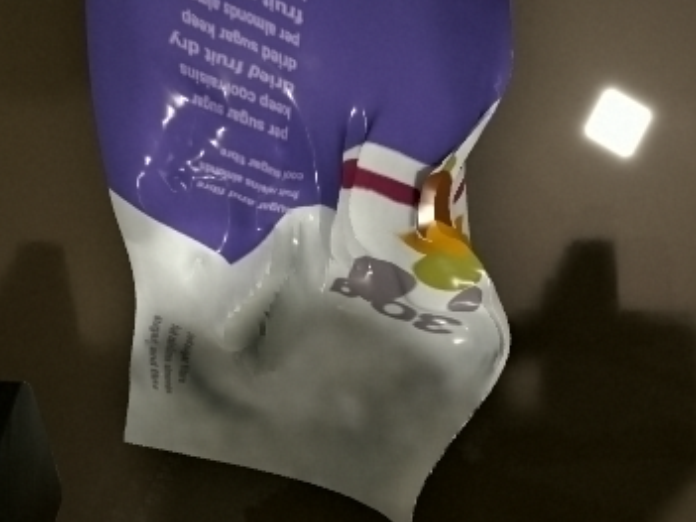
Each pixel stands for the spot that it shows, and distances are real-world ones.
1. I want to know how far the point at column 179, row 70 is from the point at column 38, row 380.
7 cm
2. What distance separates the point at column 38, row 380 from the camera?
19 cm
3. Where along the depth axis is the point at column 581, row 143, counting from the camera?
18 cm
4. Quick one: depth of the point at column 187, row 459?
20 cm
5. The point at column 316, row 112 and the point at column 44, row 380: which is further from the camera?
The point at column 44, row 380
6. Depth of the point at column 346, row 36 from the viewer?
16 cm
